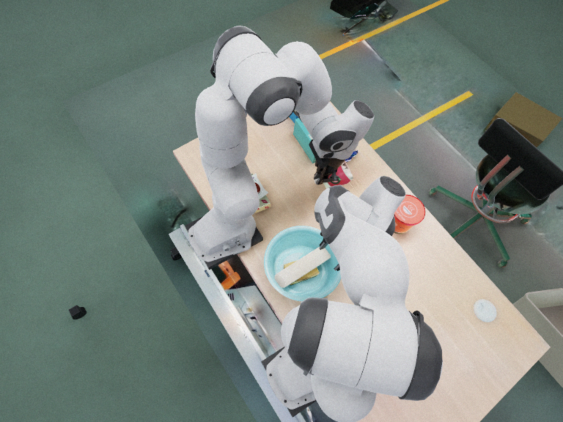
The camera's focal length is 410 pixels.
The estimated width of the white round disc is 0.07 meters.
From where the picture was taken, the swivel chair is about 1.39 meters away.
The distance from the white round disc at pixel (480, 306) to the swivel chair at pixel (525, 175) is 0.48 meters.
